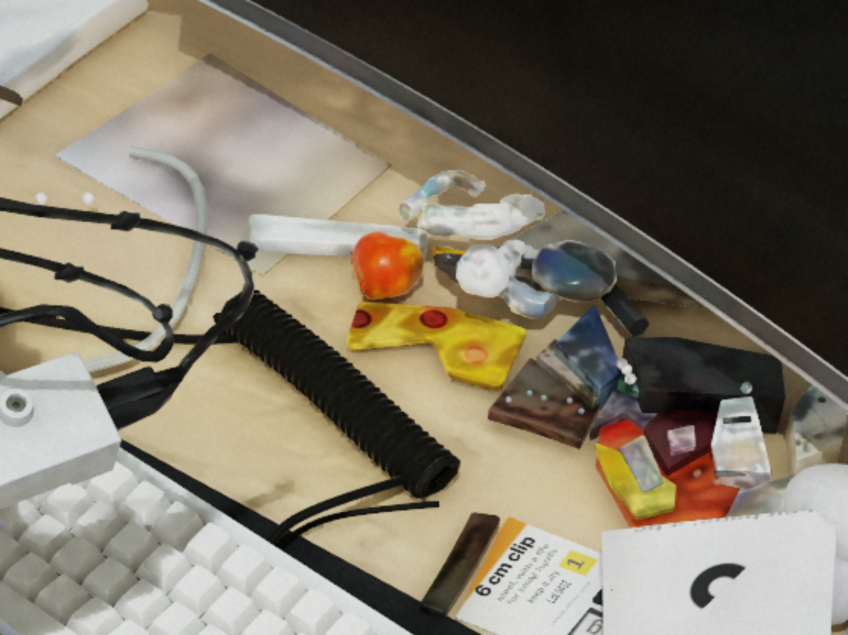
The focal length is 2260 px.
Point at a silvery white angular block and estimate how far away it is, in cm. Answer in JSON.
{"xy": [739, 445], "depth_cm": 104.3}
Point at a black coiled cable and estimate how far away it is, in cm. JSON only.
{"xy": [262, 338], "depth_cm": 109.8}
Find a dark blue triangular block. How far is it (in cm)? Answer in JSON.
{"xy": [596, 347], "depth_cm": 109.6}
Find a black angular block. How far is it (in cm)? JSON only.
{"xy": [689, 379], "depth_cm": 107.2}
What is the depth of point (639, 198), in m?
1.012
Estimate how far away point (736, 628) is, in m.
0.941
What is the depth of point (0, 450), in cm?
73.9
